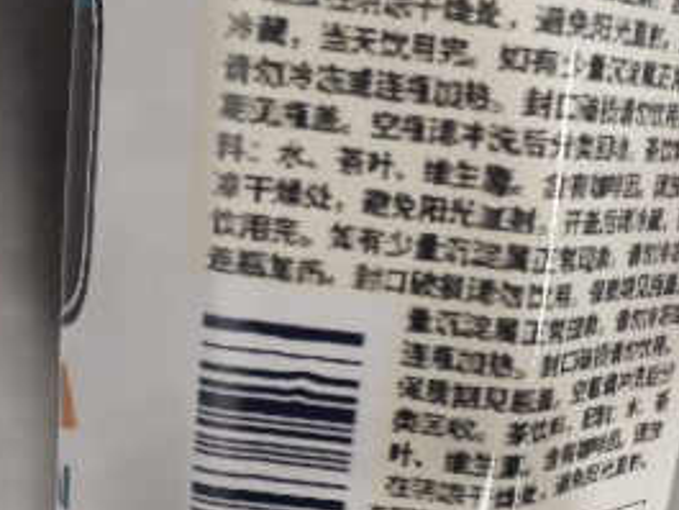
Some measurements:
The spot at pixel (108, 308) has a depth from the camera of 8.7 cm.
From where the picture was taken, the spot at pixel (336, 498) is about 7.7 cm away.
distance from the spot at pixel (108, 308) to the spot at pixel (370, 434) is roughly 2.6 cm
Looking at the spot at pixel (106, 88) and the spot at pixel (11, 339), the one further back is the spot at pixel (11, 339).
The distance between the lens and the spot at pixel (518, 39) is 7.0 cm.
